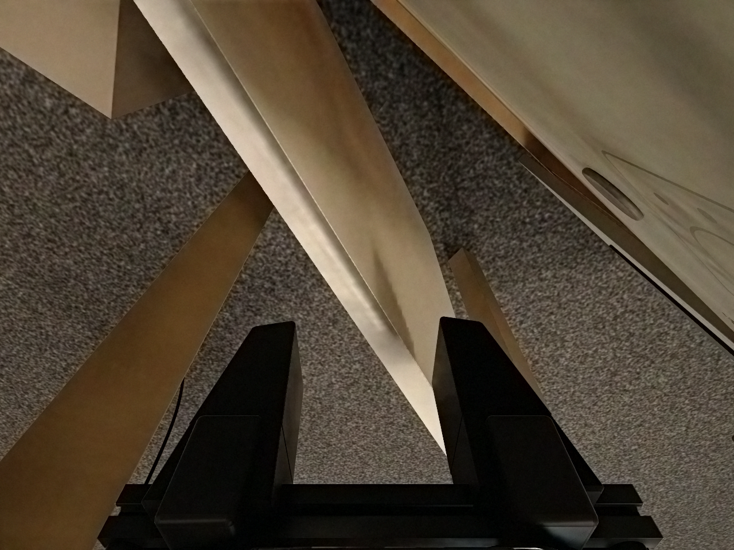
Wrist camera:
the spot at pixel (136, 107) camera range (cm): 20.1
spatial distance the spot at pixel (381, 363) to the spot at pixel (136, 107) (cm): 59.2
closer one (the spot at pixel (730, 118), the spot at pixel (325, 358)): spot at pixel (730, 118)
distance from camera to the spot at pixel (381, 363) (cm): 71.8
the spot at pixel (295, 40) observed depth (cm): 16.2
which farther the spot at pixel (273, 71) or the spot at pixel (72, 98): spot at pixel (72, 98)
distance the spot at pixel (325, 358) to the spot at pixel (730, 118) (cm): 71.7
